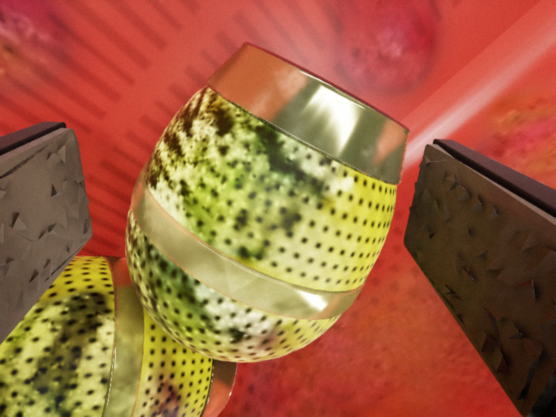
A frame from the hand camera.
**Give me the depth of the spot at (304, 272). In meters, please.**
0.06 metres

**I'm trying to tell which is farther from the camera, the spot at (461, 105) or the spot at (53, 276).**
the spot at (461, 105)

**Can you tell me whether the spot at (212, 394) or the spot at (235, 74) is closer to the camera?**
the spot at (235, 74)

**Measure the straight-line distance from the spot at (212, 394) to the spot at (300, 84). In meters, please.**
0.08 metres

**Distance between the spot at (461, 105) and the spot at (235, 74) please
In meters, please.**
0.08 metres

**Estimate the distance between the camera and the spot at (554, 114). In meters, please.**
0.10 metres

**At what distance from the camera does the spot at (300, 84) appear? In meters, please.**
0.06 metres

